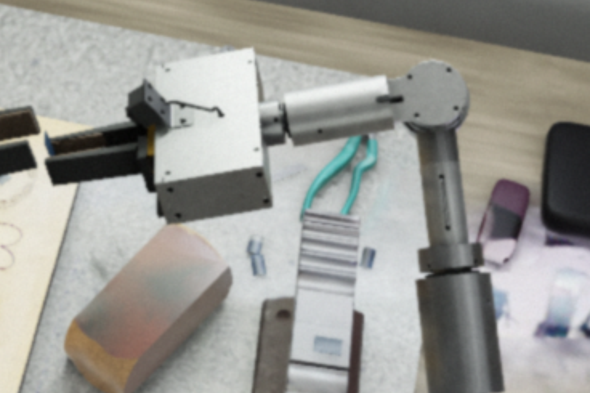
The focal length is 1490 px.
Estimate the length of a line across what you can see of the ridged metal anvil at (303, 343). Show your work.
Physical size ≈ 10.2 cm
Opposite edges: (258, 338), (362, 350)
Size in the image = √((362 - 258)² + (350 - 338)²) = 105 px
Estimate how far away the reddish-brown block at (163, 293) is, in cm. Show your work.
Physical size ≈ 17.3 cm
Opposite edges: (83, 376), (211, 244)
Size in the image = √((211 - 83)² + (376 - 244)²) = 184 px
Distance = focal length · physical size / size in the image = 1490 · 17.3 / 184 = 140.1 cm
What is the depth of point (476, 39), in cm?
192.7
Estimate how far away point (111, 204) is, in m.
1.533
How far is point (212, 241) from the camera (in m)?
1.517
